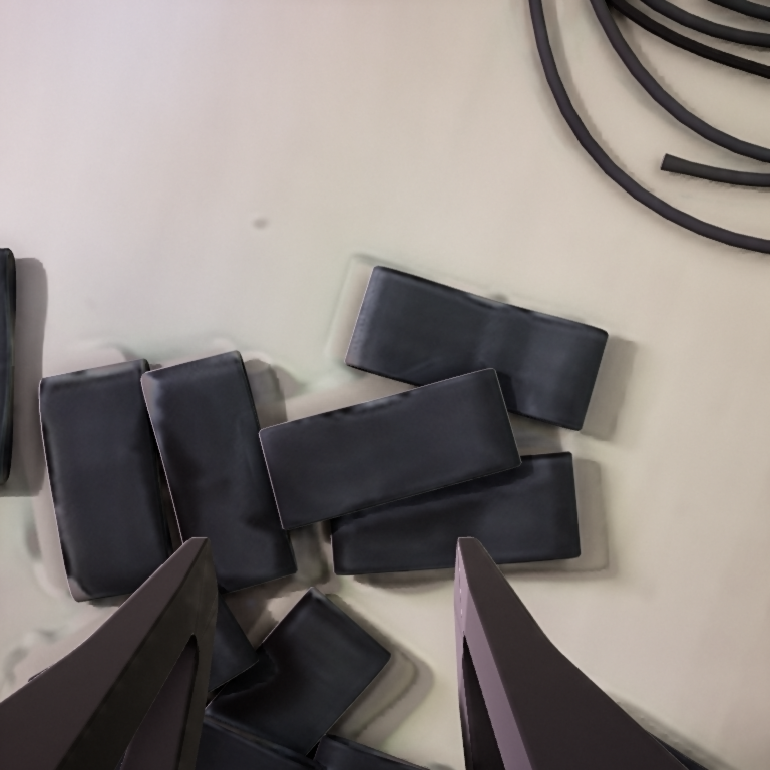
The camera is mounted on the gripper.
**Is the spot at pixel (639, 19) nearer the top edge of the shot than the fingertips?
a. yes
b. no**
a

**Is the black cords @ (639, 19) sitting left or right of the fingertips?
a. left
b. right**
b

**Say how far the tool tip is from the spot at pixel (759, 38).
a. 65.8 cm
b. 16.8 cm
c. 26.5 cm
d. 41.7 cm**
b

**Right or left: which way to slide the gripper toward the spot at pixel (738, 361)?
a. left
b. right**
b

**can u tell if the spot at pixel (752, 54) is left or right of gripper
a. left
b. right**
b

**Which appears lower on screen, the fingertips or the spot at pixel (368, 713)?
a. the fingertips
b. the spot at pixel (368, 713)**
b

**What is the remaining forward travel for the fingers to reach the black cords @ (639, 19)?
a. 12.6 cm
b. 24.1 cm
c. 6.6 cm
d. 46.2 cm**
a

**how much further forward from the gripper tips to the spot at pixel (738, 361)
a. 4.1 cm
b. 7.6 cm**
b

